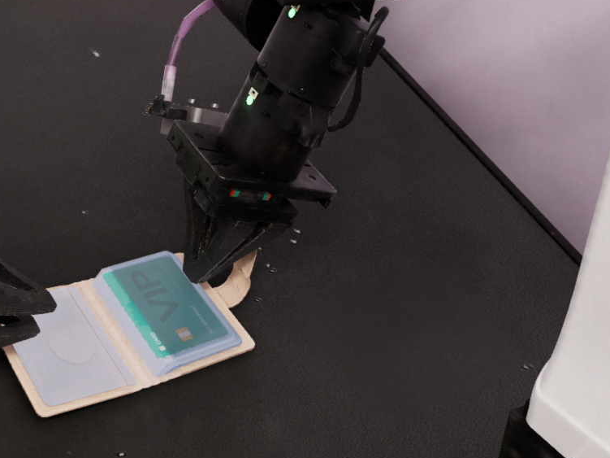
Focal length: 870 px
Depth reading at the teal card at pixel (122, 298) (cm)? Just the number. 58.5
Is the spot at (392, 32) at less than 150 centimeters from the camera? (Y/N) Y
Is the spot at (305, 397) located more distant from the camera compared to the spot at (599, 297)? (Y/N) Y
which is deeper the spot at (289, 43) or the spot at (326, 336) spot at (326, 336)
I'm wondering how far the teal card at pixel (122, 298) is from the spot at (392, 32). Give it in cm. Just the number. 61.3
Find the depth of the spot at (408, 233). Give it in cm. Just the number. 73.0
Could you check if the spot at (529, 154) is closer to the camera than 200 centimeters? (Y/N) Y
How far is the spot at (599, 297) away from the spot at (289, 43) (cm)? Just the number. 24.3
